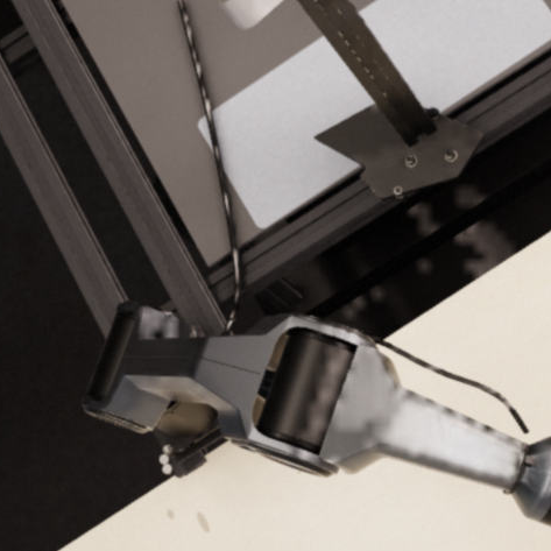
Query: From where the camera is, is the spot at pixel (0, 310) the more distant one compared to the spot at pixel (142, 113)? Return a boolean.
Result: True
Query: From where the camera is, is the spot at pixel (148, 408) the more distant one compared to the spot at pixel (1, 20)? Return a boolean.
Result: False
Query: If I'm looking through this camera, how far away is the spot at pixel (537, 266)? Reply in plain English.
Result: From where the picture was taken, the spot at pixel (537, 266) is about 146cm away.
